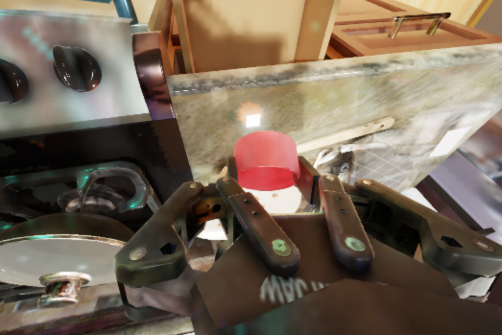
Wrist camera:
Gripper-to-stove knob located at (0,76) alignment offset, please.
Left by 260mm / up by 69mm.
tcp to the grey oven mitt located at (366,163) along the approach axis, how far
Approximately 209mm.
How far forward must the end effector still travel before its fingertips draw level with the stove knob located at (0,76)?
Approximately 78mm.
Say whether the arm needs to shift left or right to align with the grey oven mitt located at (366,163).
Right.
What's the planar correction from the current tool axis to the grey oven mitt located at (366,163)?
Right by 240mm / down by 95mm.
